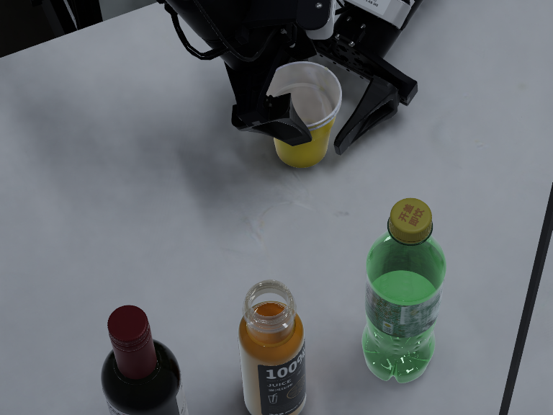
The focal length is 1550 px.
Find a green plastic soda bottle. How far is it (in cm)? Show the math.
Pixel: (399, 333)
Edge pixels: (364, 297), (440, 305)
Size in the image = sqrt((440 - 364)^2 + (305 - 297)^2) = 76 px
Physical size: about 6.1 cm
Depth = focal length * physical size / size in the image = 1550 * 6.1 / 76 = 124.4 cm
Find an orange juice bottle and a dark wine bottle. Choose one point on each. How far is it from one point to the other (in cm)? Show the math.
Orange juice bottle: at (271, 363), depth: about 121.1 cm
Dark wine bottle: at (141, 377), depth: about 115.7 cm
Offset in the image plane: about 9.7 cm
Depth offset = 121.1 - 115.7 = 5.4 cm
Total distance = sqrt(offset in the image plane^2 + depth offset^2) = sqrt(9.7^2 + 5.4^2) = 11.1 cm
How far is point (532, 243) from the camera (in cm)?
140.2
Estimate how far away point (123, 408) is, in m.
1.174
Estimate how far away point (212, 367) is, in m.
1.348
